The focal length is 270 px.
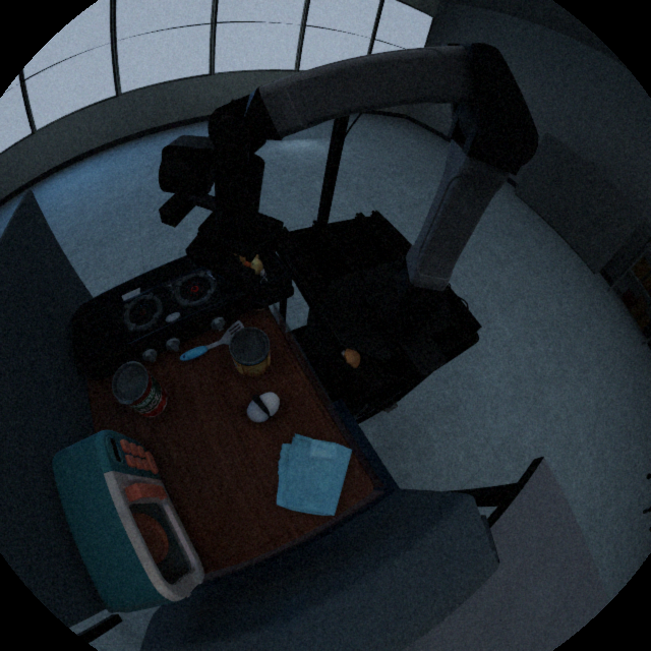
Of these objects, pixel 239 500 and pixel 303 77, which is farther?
pixel 239 500

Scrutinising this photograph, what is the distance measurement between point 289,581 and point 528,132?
65.3cm

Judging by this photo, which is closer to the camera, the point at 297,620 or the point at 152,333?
the point at 297,620

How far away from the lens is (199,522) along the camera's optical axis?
30.0cm

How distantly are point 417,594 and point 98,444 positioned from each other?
421mm

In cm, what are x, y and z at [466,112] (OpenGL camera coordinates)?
(14.1, 21.3, -18.9)

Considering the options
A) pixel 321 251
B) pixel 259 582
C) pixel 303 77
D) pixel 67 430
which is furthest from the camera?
pixel 321 251

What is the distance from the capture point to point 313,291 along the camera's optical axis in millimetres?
566

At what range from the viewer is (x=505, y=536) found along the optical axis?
30.1cm

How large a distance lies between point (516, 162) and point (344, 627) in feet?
1.783

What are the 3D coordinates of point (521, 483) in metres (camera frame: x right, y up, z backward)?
(0.378, -0.305, -0.370)

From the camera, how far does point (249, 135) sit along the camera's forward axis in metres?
0.198

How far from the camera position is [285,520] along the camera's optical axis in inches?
12.84

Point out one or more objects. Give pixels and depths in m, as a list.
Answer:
- light blue cloth (300, 463): 0.372 m
- tomato sauce can (153, 402): 0.346 m
- teal toy microwave (129, 493): 0.209 m
- pineapple can (255, 357): 0.412 m
- spatula (197, 351): 0.442 m
- white egg (257, 405): 0.382 m

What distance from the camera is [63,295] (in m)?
0.379

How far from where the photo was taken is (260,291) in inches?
19.42

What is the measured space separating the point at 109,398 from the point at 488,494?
0.839 m

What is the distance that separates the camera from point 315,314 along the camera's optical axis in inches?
22.70
